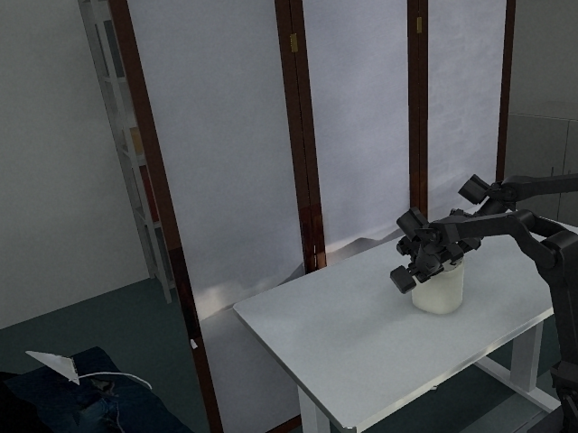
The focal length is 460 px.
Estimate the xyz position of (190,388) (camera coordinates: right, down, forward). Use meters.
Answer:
(-0.467, 0.813, 2.188)

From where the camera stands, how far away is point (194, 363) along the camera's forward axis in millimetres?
1539

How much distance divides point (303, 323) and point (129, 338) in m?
1.67

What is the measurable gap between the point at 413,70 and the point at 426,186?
1.495 ft

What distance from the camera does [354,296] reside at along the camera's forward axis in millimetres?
1389

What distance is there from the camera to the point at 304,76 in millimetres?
1433

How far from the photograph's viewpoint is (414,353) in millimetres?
1130

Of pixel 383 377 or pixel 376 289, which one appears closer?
pixel 383 377

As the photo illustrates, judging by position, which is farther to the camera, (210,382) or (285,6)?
(210,382)

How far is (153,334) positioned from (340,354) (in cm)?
175.0

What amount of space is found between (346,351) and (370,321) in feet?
0.46

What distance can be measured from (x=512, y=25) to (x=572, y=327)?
143.5 cm

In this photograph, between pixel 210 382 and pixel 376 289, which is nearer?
pixel 376 289

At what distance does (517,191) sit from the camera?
118.2 centimetres

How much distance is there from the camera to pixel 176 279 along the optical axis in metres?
1.42

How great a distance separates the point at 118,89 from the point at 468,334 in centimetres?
206.5

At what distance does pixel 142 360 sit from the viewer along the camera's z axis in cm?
242.0

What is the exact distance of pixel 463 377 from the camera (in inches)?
80.98

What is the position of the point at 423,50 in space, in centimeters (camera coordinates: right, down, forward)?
(47.3, -58.4, 163.3)

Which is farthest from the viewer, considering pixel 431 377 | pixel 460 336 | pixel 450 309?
pixel 450 309

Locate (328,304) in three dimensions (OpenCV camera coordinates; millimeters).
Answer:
(116, 259, 1365)

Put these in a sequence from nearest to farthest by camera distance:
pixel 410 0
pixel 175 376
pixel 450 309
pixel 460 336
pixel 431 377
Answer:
pixel 431 377 → pixel 460 336 → pixel 450 309 → pixel 410 0 → pixel 175 376

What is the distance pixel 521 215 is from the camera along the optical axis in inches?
33.06
